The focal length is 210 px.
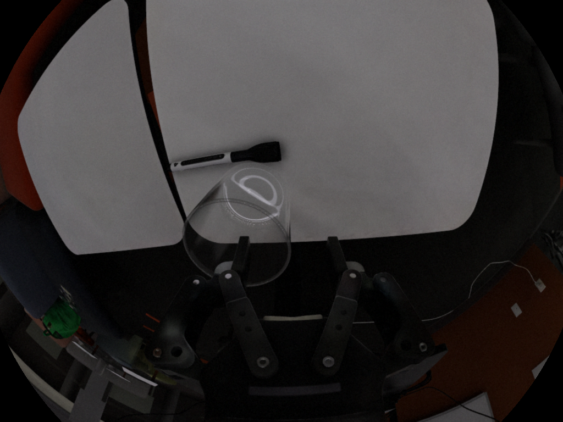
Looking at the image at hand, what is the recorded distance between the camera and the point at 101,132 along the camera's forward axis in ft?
0.611

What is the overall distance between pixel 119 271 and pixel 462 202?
1.986m

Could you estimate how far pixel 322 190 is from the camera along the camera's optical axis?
0.217 metres

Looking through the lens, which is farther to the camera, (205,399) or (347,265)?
(347,265)

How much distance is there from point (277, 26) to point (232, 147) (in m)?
0.128

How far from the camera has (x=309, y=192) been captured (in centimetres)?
21.8

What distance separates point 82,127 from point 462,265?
193.4cm

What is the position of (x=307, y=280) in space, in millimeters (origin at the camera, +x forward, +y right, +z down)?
(1179, 153, 408)

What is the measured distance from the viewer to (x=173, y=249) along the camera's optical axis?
112.0 centimetres

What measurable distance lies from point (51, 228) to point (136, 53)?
115.8 centimetres

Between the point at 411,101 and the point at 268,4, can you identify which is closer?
the point at 268,4

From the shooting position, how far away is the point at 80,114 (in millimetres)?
170

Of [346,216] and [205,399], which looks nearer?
[205,399]

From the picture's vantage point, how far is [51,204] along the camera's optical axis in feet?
0.817

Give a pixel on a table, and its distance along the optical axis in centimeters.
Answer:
(95,145), 19.5 centimeters

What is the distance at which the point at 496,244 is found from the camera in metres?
1.011

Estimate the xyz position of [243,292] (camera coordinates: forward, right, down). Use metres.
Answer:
(0.105, -0.020, 0.044)

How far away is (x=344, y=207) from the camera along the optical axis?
226 mm
